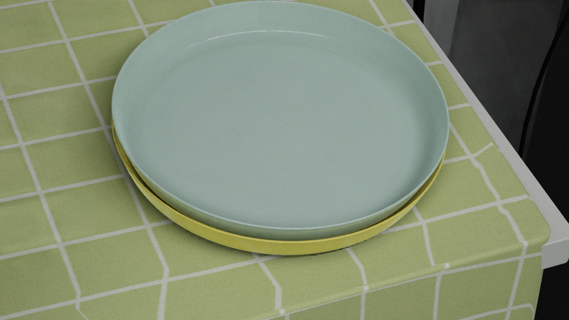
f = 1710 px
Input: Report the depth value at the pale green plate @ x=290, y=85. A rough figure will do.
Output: Approximately 38 inches
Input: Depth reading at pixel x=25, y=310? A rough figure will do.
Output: Approximately 34 inches
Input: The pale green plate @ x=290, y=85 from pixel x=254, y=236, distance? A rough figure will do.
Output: Approximately 5 inches
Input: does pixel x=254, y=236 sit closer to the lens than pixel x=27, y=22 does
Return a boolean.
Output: True
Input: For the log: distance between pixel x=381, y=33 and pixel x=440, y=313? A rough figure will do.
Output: Approximately 7 inches
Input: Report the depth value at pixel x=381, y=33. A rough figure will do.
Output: Approximately 39 inches
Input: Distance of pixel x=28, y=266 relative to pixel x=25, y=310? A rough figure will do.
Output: Approximately 1 inch
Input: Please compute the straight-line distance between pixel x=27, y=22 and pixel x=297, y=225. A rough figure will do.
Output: Approximately 9 inches
